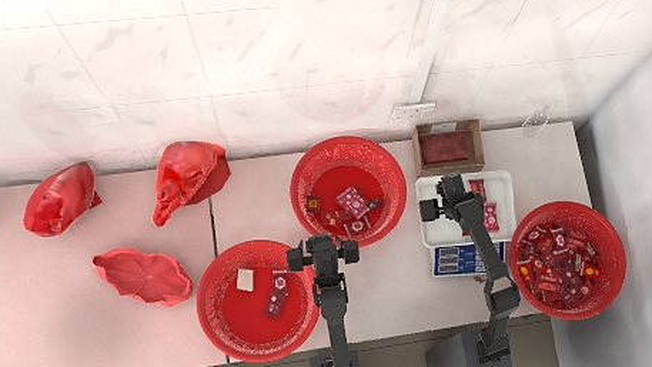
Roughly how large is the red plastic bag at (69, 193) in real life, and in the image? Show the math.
True size ≈ 24.3 cm
Edges: (24, 228), (95, 174)
Size in the image = √((95 - 24)² + (228 - 174)²) = 89 px
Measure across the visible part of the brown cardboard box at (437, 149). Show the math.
True size ≈ 22.2 cm
Edges: (413, 152), (483, 144)
Size in the image = √((483 - 413)² + (152 - 144)²) = 70 px
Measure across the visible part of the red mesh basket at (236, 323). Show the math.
True size ≈ 34.6 cm
Edges: (258, 240), (258, 362)
Size in the image = 362 - 240 = 122 px
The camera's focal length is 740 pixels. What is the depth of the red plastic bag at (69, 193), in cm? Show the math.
Depth = focal length × true size / size in the image = 740 × 24.3 / 89 = 202.0 cm
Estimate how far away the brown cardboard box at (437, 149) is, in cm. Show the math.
Depth = focal length × true size / size in the image = 740 × 22.2 / 70 = 234.7 cm
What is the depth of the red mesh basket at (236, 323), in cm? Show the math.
Depth = focal length × true size / size in the image = 740 × 34.6 / 122 = 209.9 cm
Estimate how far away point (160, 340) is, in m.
2.131
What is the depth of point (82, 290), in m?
2.136
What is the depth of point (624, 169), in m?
2.300
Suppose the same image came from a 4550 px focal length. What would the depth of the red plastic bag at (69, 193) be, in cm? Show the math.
Depth = focal length × true size / size in the image = 4550 × 24.3 / 89 = 1242.3 cm
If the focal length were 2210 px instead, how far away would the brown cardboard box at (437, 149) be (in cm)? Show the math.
Depth = focal length × true size / size in the image = 2210 × 22.2 / 70 = 700.9 cm
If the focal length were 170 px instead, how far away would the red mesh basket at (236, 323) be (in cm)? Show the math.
Depth = focal length × true size / size in the image = 170 × 34.6 / 122 = 48.2 cm
